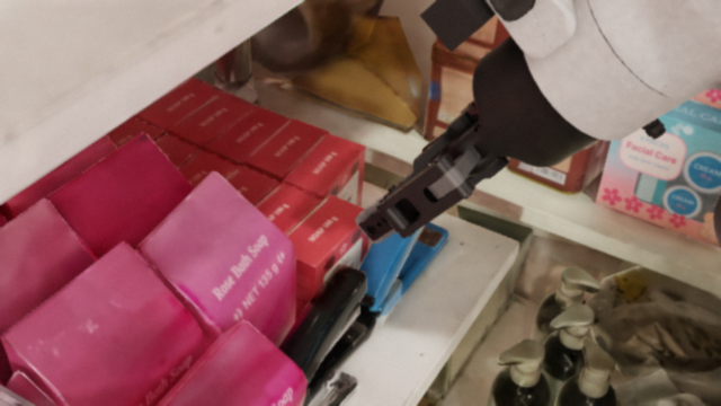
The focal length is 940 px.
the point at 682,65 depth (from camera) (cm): 43.9
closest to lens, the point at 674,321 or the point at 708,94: point at 708,94
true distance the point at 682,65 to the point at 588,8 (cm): 5.1
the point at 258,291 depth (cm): 57.8
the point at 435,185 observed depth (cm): 51.1
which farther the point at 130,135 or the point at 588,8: point at 130,135
